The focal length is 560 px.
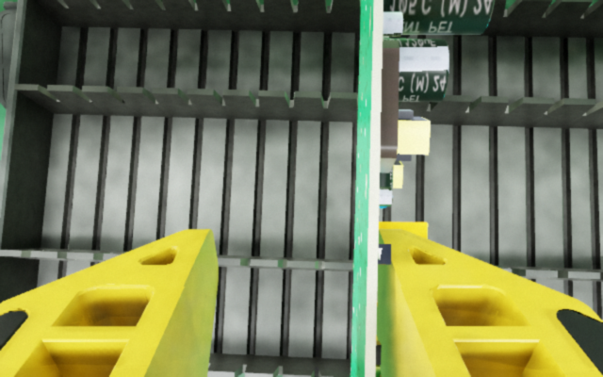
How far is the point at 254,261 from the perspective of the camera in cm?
19.3

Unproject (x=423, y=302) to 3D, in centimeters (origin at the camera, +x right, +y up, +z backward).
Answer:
(1.7, -1.6, -7.9)

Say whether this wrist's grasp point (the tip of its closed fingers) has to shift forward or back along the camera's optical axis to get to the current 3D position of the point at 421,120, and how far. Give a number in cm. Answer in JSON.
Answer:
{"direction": "forward", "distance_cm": 2.0}

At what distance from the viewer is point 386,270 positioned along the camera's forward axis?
94mm

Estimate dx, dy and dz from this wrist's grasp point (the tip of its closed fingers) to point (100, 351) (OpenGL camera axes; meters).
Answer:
(-0.025, -0.010, 0.035)

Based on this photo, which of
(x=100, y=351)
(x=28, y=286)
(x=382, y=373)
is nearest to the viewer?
(x=100, y=351)

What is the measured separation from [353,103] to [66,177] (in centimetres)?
12.1

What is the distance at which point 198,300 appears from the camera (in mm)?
94

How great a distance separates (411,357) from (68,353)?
0.05 m

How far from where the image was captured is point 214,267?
4.20 inches

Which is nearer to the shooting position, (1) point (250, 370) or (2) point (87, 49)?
(1) point (250, 370)

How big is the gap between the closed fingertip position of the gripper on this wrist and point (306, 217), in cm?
11.6

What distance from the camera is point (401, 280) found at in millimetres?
84

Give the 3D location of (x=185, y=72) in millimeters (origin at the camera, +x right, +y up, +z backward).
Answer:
(-48, 48, -233)

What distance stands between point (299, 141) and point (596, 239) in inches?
4.84

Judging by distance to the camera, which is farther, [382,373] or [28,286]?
[28,286]

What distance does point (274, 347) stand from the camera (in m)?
0.22

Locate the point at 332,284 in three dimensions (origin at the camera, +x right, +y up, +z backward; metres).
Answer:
(0.012, -0.037, -0.220)

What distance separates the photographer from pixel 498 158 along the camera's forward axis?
224mm

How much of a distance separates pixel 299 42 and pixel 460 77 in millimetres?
68

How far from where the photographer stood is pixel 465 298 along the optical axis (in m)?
0.09

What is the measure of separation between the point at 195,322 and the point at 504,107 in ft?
0.50

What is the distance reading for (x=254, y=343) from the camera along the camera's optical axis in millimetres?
219

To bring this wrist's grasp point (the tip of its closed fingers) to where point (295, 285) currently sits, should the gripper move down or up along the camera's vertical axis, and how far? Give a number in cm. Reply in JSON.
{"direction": "down", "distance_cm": 2.6}

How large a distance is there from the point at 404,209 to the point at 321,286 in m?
0.04

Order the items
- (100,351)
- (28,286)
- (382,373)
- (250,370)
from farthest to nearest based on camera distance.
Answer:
(28,286), (250,370), (382,373), (100,351)

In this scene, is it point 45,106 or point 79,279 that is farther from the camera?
point 45,106
